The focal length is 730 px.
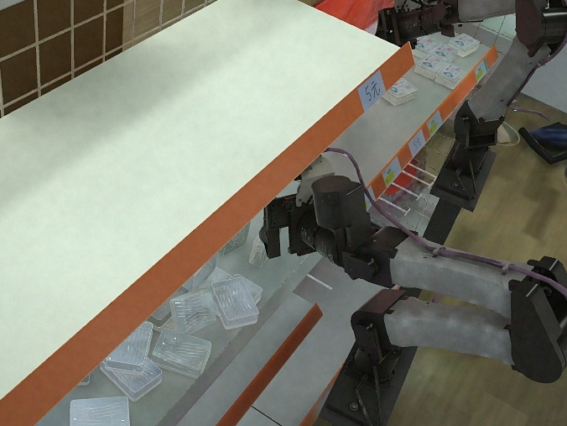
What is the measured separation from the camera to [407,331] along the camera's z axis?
40.43 inches

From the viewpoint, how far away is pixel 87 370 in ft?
2.219

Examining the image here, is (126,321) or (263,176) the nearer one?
(126,321)

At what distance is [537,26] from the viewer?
1300mm

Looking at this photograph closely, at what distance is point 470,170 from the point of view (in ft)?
5.158

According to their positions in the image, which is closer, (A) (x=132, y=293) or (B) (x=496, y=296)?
(A) (x=132, y=293)

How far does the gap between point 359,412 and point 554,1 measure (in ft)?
2.736

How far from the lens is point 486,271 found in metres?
0.911

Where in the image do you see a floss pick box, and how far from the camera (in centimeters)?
[136, 391], 104.4 centimeters

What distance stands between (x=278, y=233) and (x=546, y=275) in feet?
1.356

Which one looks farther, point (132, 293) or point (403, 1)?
point (403, 1)

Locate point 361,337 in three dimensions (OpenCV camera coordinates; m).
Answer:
(0.114, 0.182, 1.069)

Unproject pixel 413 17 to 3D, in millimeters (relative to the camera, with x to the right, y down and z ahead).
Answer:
(286, -432, 1625)

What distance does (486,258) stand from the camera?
0.917m

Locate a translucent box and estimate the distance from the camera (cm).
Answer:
(446, 74), 188.2 cm

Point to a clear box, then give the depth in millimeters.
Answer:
(94, 415), 1003 millimeters

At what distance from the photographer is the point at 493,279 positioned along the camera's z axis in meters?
0.897

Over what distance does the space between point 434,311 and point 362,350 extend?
0.466ft

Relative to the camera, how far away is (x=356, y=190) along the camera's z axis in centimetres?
101.5

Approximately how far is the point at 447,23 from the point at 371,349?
0.782 m
